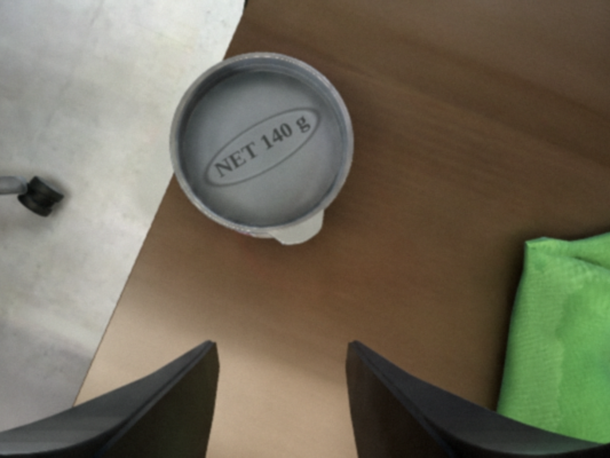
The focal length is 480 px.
the grey office chair seen at (x=45, y=199) camera depth (millimeters): 861
the surface at (x=100, y=379) distance from viewpoint (millimeters): 217
nearer the camera, the surface at (x=354, y=371) or the surface at (x=347, y=437): surface at (x=354, y=371)
point-to-point distance the surface at (x=354, y=371)–the grey office chair seen at (x=45, y=199) (millimeters): 896
